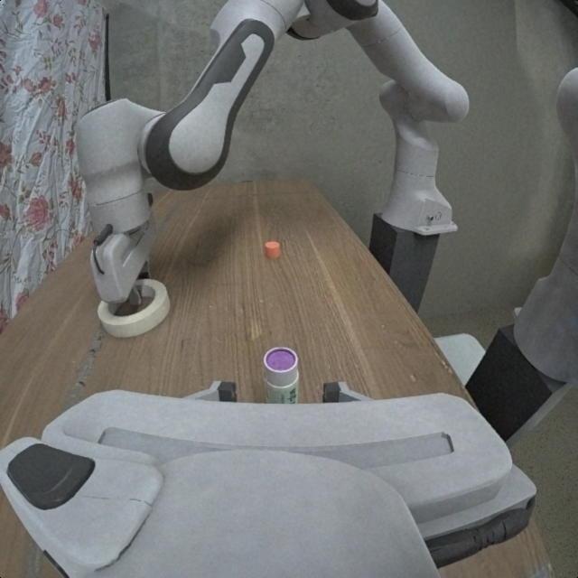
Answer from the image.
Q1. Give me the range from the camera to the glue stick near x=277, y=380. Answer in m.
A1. Approximately 0.194 m

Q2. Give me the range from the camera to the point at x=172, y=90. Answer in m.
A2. Approximately 0.819 m

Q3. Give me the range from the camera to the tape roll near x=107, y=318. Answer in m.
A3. Approximately 0.338 m

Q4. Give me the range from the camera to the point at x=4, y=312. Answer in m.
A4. Approximately 0.348 m

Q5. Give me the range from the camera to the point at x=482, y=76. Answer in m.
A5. Approximately 0.846 m

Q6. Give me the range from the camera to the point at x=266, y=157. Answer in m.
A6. Approximately 1.033 m

